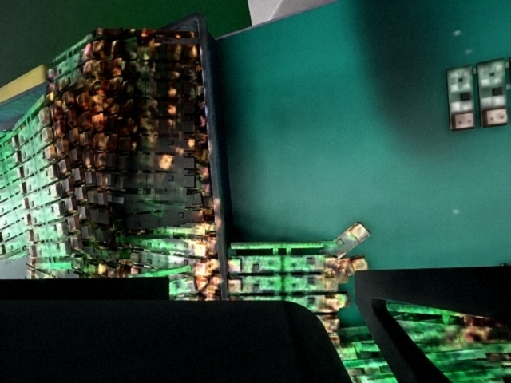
Report fingertip-to-board panel located at column 32, row 234 range. (Unit: inches)
=> 7.0 inches
left or right to line up w/ the surface at column 404, row 188?
=> Right
Please say if the surface at column 132, row 60 is on the left or right of the tool.
=> Left
Along the approach vector, what's the offset from the TCP to the circuit board strip located at column 465, row 111? (Unit: inches)
=> 0.4 inches
How far left or right should I steer the arm to line up with the circuit board strip located at column 465, row 111? (Unit: inches)
=> Right 4.0 inches
